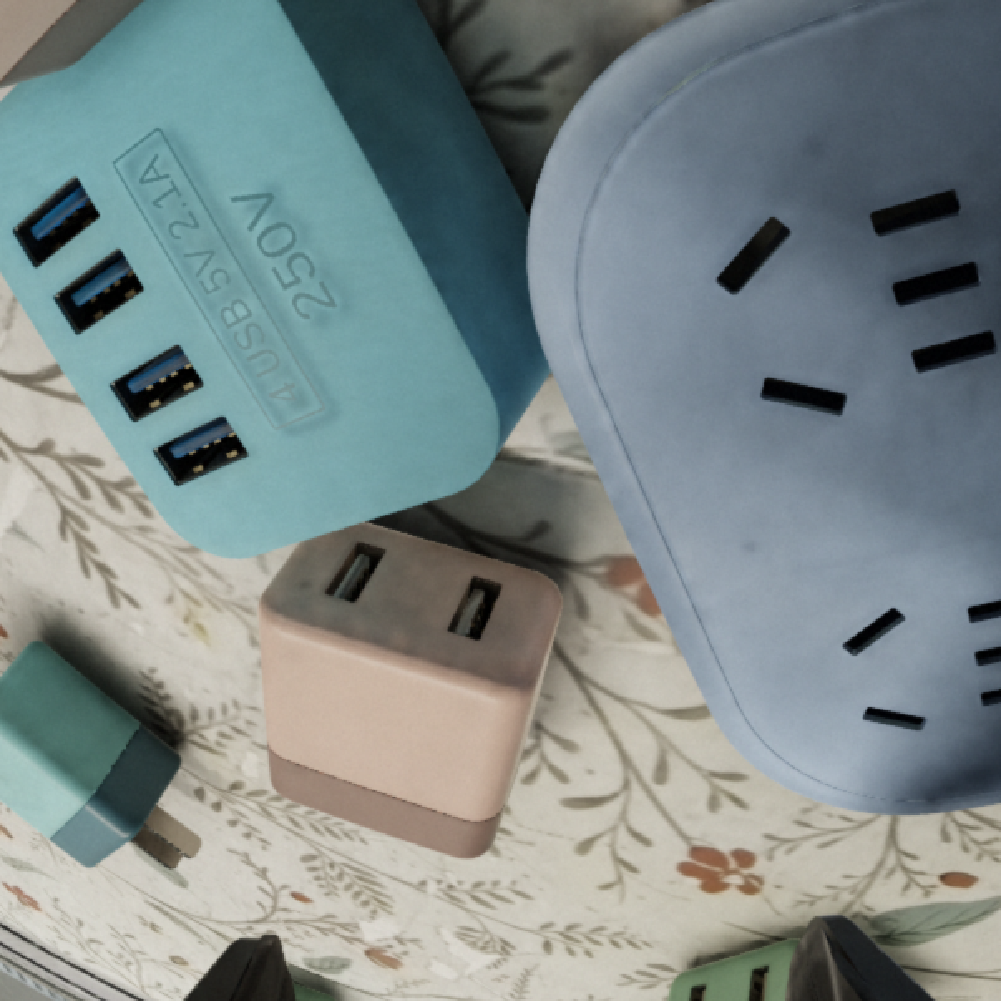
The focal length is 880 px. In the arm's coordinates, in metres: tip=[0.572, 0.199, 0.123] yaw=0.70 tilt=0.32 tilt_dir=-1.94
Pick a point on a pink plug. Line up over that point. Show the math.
Pink plug: pixel (399, 737)
Spot straight below the gripper: (623, 655)
Error right in the picture ≈ -0.028 m
Error up in the picture ≈ 0.004 m
Picture right, in the arm's axes = (cos(yaw), sin(yaw)) = (cos(0.70), sin(0.70)) = (0.765, 0.644)
Picture up, in the arm's axes = (-sin(yaw), cos(yaw)) = (-0.644, 0.765)
Move = error right · picture right + error up · picture up = -0.028 · (0.765, 0.644) + 0.004 · (-0.644, 0.765) = (-0.024, -0.015) m
Target = tip + move = (0.572, 0.199) + (-0.024, -0.015) = (0.548, 0.184) m
Distance to move = √((-0.024)² + (-0.015)²) = 0.028 m
Already lined up (within 0.02 m)? 0.028 ≥ 0.02, so no
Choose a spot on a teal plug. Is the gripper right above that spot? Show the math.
Teal plug: pixel (45, 737)
Spot straight below the gripper: (623, 655)
Error right in the picture ≈ -0.118 m
Error up in the picture ≈ -0.030 m
Picture right, in the arm's axes = (cos(yaw), sin(yaw)) = (cos(0.70), sin(0.70)) = (0.765, 0.644)
Picture up, in the arm's axes = (-sin(yaw), cos(yaw)) = (-0.644, 0.765)
Move = error right · picture right + error up · picture up = -0.118 · (0.765, 0.644) + (-0.030) · (-0.644, 0.765) = (-0.071, -0.099) m
Target = tip + move = (0.572, 0.199) + (-0.071, -0.099) = (0.501, 0.100) m
Distance to move = √((-0.071)² + (-0.099)²) = 0.122 m
Lined up (within 0.02 m)? 0.122 ≥ 0.02, so no
